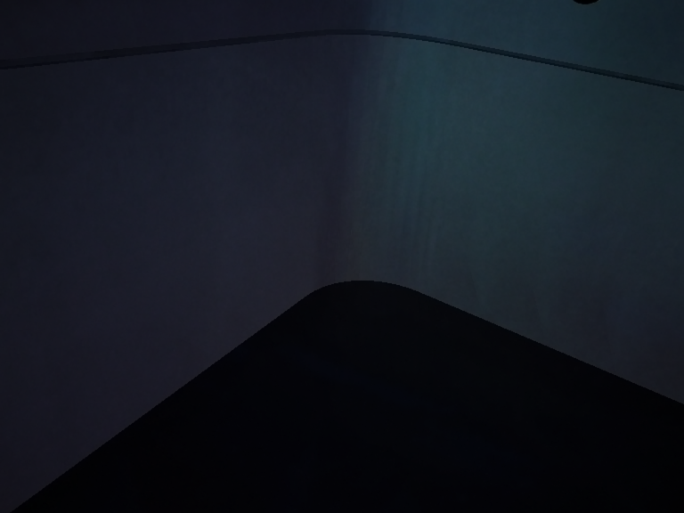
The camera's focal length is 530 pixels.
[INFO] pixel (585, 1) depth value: 0.210 m.
